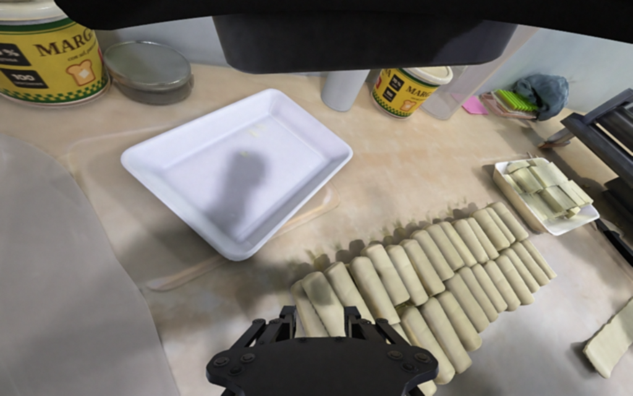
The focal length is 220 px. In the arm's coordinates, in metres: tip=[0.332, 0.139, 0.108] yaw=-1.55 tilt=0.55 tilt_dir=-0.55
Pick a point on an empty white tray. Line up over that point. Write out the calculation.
Empty white tray: pixel (257, 181)
Where the gripper would land: (292, 323)
Error right in the image ≈ -0.059 m
Error up in the image ≈ 0.164 m
Image right, in the arm's axes = (cos(yaw), sin(yaw)) = (cos(-1.55), sin(-1.55)) = (0.021, -1.000)
Image up, in the arm's axes = (-sin(yaw), cos(yaw)) = (1.000, 0.021)
Move = error right × image right + error up × image up = -0.059 × (0.021, -1.000) + 0.164 × (1.000, 0.021) = (0.163, 0.062) m
Goal = tip + move = (0.332, 0.139) + (0.163, 0.062) = (0.495, 0.201) m
Distance to move = √(0.163² + 0.062²) = 0.174 m
Already lined up (within 0.02 m)? 0.174 ≥ 0.02, so no
